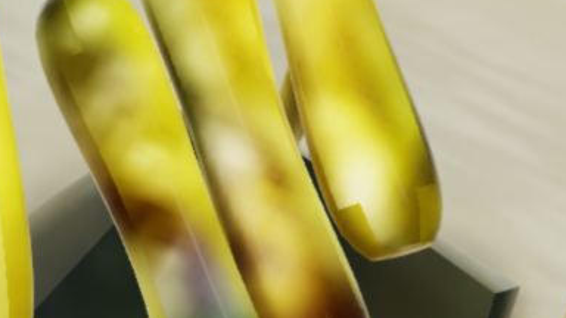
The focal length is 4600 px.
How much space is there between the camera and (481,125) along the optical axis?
692 mm

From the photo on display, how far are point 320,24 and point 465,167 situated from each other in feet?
0.405

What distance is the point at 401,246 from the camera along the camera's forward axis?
0.564m

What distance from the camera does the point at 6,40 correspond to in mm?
691

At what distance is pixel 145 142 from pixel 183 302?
0.88 inches

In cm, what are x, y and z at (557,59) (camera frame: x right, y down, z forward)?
(4.2, -1.5, 69.8)

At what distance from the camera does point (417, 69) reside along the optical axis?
695mm

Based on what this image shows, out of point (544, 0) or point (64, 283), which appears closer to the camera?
point (64, 283)

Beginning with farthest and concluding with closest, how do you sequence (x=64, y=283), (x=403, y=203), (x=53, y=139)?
(x=53, y=139)
(x=64, y=283)
(x=403, y=203)

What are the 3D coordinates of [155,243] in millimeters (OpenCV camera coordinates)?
(-15, 10, 544)

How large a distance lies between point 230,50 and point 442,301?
0.114 meters

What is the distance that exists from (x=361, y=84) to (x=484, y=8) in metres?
0.135

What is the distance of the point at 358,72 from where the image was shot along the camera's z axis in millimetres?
568

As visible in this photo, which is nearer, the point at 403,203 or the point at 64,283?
the point at 403,203

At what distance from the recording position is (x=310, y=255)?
0.550 metres

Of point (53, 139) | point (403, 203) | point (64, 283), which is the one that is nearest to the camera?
point (403, 203)

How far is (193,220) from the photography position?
21.45 inches

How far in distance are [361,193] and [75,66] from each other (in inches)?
1.50

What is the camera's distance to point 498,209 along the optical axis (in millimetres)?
687

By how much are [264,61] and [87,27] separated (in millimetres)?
22

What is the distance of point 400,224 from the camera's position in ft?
1.850

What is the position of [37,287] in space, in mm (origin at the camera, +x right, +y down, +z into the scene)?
(-34, 18, 643)
